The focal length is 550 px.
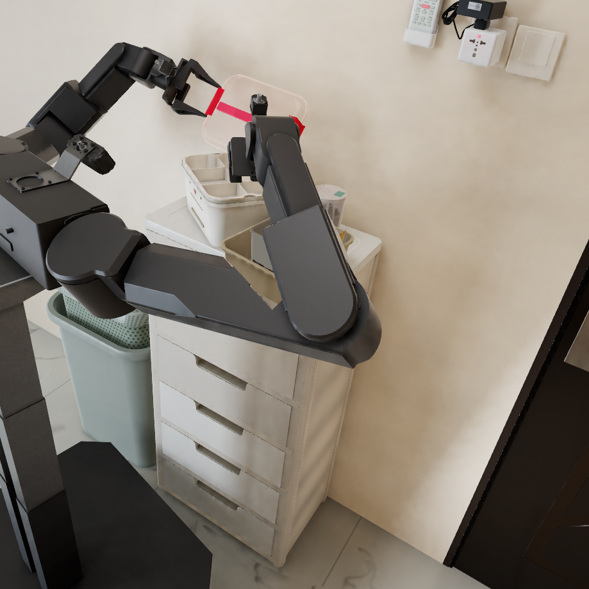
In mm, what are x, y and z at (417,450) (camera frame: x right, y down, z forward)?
(351, 443, 1580)

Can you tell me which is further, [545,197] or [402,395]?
[402,395]

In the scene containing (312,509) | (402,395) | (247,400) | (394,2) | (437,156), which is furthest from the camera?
(312,509)

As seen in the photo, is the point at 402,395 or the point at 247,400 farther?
the point at 402,395

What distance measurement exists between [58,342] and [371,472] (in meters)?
1.45

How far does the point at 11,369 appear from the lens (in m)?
0.94

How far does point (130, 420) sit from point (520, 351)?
3.928 feet

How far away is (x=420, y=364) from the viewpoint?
1430 mm

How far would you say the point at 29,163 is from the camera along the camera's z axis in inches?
36.66

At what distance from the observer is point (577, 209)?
1.05m

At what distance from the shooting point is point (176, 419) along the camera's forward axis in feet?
5.25

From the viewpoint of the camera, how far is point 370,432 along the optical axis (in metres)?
1.65

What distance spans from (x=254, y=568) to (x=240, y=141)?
52.57 inches

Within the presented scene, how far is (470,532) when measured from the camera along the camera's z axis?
5.345 feet

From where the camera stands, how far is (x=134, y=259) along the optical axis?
74.6cm

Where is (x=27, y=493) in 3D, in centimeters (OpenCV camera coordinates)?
(-52.2, 38.9, 110.4)

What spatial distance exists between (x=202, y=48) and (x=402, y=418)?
3.669 ft
